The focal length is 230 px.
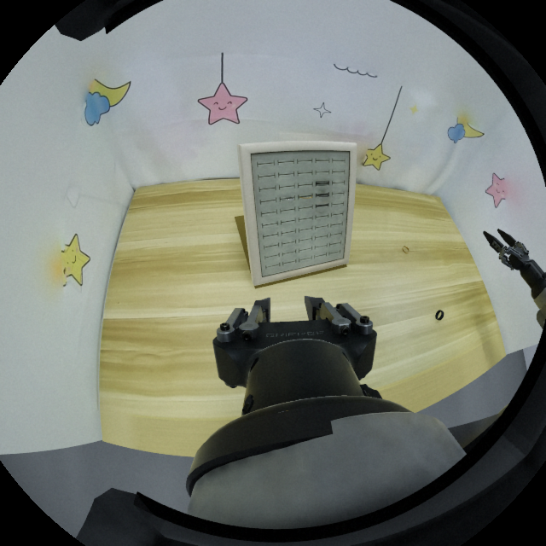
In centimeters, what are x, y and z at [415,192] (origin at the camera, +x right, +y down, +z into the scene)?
(49.0, -27.8, 64.8)

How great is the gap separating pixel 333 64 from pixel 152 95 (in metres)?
0.372

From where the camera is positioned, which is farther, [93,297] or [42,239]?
[93,297]

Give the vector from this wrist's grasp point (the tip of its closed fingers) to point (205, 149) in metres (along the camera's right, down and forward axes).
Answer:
(-0.175, -0.317, 0.233)

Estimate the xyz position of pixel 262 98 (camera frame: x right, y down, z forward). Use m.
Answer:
(-0.023, -0.371, 0.387)

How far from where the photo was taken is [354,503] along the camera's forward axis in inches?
0.68

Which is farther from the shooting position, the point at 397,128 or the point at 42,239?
the point at 397,128

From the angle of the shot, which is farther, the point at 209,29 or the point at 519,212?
the point at 519,212

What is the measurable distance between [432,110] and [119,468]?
1.840m

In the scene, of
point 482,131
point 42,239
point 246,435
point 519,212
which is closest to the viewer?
point 246,435

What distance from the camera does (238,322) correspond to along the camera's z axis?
140 mm

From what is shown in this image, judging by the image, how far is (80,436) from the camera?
0.617 ft

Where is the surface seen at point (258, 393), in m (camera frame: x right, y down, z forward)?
(-0.005, 0.039, 0.067)

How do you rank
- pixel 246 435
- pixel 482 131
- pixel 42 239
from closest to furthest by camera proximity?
pixel 246 435 < pixel 42 239 < pixel 482 131

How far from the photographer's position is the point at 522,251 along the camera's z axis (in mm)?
288

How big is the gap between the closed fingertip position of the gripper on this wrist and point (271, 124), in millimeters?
414

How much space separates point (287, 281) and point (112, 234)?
1.260 ft

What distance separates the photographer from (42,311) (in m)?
0.192

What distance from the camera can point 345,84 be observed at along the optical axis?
1.152 ft

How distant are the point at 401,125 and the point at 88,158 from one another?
2.329 feet

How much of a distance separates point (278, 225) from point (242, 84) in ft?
1.050

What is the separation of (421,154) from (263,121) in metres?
0.438

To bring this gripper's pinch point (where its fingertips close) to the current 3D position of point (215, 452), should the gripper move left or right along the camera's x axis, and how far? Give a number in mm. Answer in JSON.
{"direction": "left", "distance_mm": 27}

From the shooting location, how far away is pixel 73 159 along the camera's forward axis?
259 mm

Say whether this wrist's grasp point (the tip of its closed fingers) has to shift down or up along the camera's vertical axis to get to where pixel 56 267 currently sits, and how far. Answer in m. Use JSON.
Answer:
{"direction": "up", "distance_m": 0.034}

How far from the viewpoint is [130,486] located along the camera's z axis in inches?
23.69

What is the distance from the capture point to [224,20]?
0.217 meters
